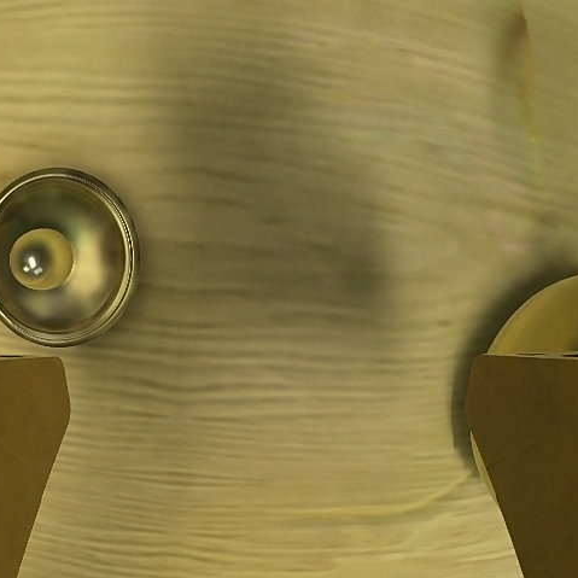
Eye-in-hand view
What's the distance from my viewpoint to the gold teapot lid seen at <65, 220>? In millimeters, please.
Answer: ~166 millimeters
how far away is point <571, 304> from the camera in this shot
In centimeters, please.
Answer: ~15.8 centimeters
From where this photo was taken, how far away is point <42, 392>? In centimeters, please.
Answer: ~7.5 centimeters
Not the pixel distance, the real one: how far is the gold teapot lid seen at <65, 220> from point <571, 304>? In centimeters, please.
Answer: ~20.4 centimeters
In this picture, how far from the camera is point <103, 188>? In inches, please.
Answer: ~6.8 inches
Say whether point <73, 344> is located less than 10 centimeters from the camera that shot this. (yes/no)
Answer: no
